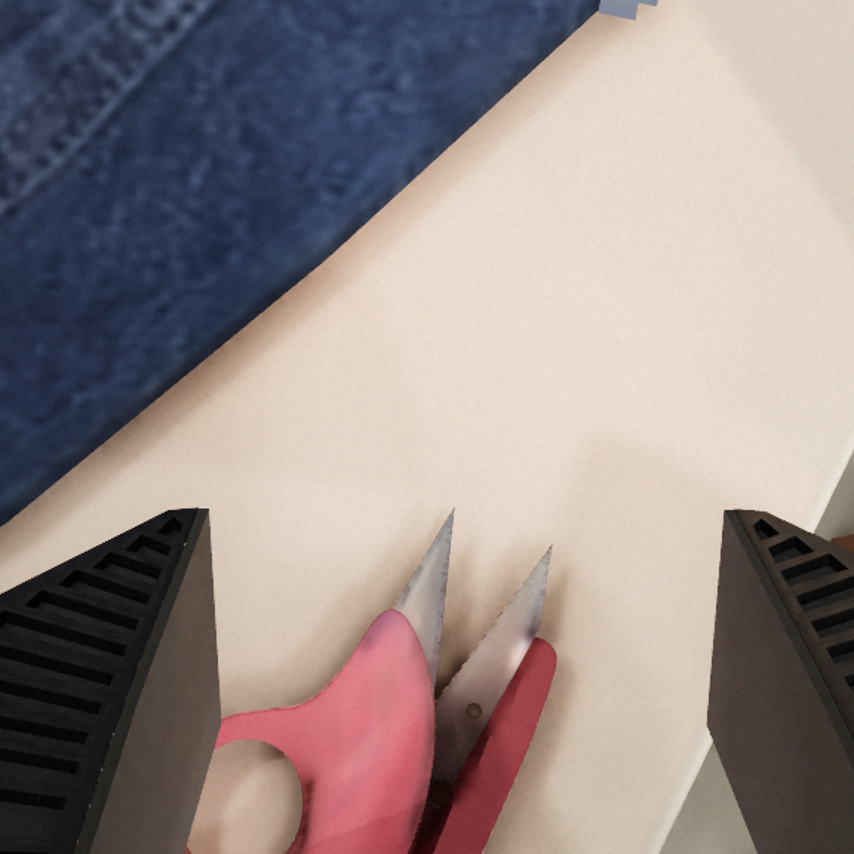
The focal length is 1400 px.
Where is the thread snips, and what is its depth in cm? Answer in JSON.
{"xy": [384, 755], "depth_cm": 19.9}
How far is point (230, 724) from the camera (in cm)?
19.9
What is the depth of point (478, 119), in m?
0.219
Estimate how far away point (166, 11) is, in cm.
21.4
